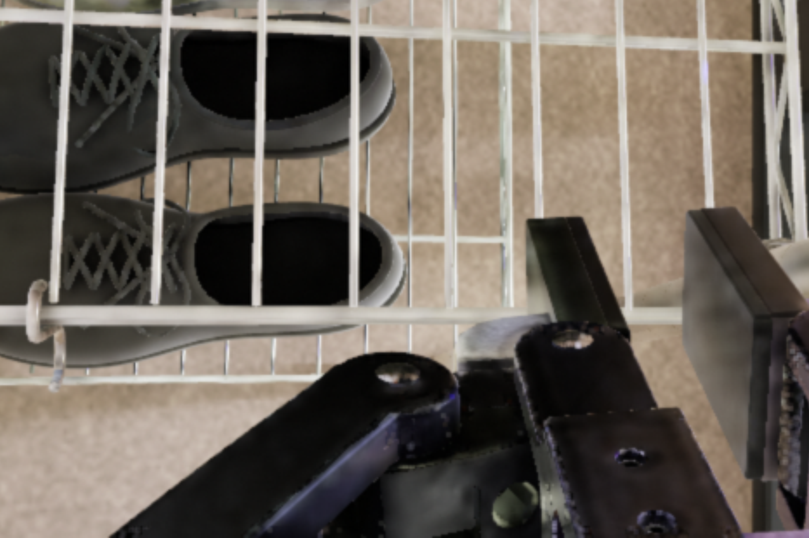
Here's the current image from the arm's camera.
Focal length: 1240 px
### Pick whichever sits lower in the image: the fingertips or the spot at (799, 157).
the fingertips

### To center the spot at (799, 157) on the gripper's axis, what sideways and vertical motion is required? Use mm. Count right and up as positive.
[107, -60]

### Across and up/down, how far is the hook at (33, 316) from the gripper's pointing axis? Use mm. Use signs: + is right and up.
[-139, -86]

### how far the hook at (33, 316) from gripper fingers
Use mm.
243

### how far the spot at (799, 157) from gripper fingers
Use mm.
270

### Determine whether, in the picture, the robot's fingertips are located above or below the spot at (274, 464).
above

